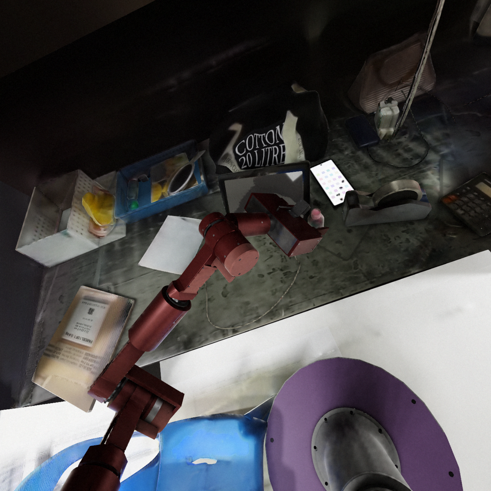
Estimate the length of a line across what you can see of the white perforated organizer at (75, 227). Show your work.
True span ≈ 30.2 cm
Edges: (53, 178), (83, 253)
Apparent span = √((83 − 53)² + (253 − 178)²) = 81 px
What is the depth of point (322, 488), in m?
0.730
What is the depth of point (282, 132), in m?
0.731
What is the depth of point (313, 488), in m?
0.735
